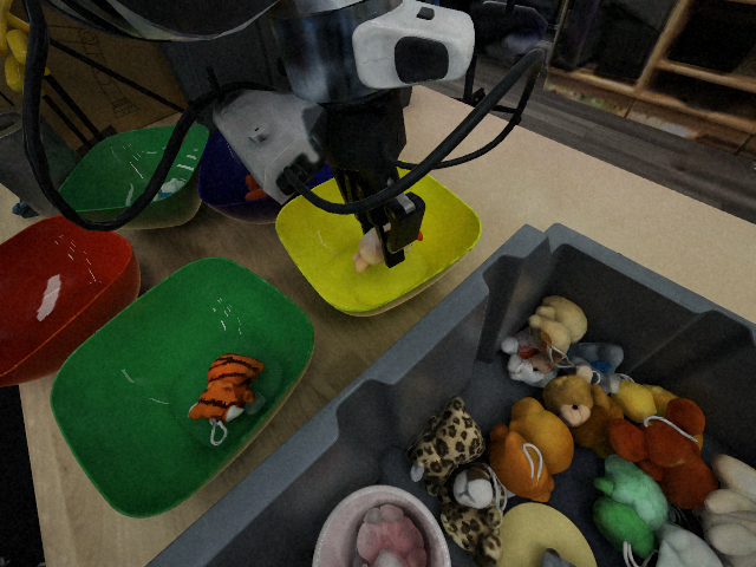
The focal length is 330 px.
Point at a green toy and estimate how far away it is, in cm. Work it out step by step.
Location: (646, 503)
Opposite edges: (600, 530), (658, 485)
Span in pixels = √((658 − 600)² + (530 − 485)²) = 73 px
Actual span ≈ 5.6 cm
Depth = focal length × actual span / span in pixels = 330 × 5.6 / 73 = 25.3 cm
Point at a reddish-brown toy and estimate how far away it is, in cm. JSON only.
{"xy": [684, 471], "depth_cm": 24.2}
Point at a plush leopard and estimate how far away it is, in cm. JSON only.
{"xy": [477, 529], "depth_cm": 23.6}
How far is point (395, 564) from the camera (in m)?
0.213
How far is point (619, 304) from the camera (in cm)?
27.3
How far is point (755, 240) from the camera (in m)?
0.405
